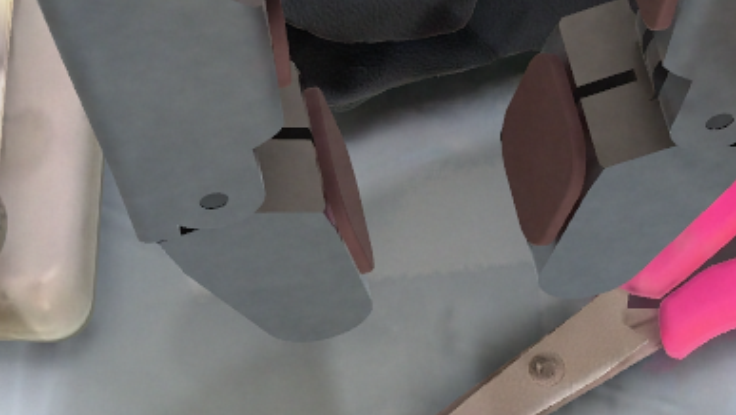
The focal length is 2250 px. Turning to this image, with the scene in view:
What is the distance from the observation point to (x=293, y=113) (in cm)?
39.8

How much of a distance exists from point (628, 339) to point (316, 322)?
0.273ft

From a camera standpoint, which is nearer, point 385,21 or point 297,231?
point 297,231

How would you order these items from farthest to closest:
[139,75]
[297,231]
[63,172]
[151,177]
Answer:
[63,172] > [297,231] > [151,177] > [139,75]

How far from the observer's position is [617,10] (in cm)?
40.7

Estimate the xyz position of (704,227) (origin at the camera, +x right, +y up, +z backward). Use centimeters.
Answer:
(7.2, -0.4, -48.0)

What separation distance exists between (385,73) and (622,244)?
0.280 ft

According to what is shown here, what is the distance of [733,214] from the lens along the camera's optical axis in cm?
48.2

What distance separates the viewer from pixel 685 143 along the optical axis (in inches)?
15.30

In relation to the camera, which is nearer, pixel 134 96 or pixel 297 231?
pixel 134 96

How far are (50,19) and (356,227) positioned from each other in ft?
0.31

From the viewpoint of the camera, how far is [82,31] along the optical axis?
329 millimetres

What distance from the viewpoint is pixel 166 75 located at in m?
0.34

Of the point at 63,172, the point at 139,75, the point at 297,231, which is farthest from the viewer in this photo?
the point at 63,172

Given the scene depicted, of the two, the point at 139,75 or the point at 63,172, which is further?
the point at 63,172

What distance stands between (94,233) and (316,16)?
6.5 centimetres

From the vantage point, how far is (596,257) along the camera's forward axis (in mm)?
420

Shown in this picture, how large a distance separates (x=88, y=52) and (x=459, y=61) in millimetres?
165

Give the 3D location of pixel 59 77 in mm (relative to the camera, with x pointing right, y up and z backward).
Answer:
(-65, 27, -474)

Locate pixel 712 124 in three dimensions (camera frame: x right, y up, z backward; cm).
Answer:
(5.9, 1.4, -38.6)

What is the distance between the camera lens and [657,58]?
15.26 inches

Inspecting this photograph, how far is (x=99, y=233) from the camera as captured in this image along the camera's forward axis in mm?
471
